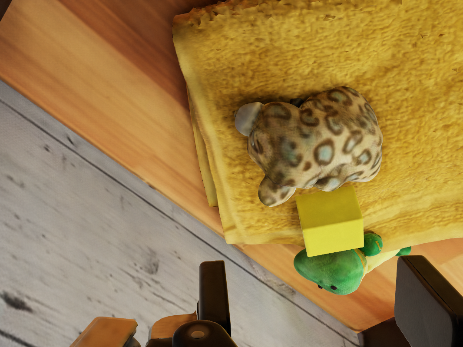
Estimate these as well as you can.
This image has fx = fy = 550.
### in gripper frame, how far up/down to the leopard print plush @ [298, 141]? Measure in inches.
up by 1.1 inches

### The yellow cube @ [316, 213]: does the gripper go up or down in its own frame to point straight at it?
down

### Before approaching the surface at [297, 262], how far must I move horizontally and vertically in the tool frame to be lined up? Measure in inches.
right by 0.8 inches, then down by 2.2 inches

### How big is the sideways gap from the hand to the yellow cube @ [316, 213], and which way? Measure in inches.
right by 0.9 inches

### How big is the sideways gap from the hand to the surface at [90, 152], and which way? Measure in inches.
left by 3.5 inches

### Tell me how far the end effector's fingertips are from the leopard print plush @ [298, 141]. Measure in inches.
roughly 3.0 inches

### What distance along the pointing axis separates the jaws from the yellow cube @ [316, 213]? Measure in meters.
roughly 0.102 meters

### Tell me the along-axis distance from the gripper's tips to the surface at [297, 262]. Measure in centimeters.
roughly 13.4 centimeters

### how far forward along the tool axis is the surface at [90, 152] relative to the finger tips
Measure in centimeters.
roughly 12.4 centimeters

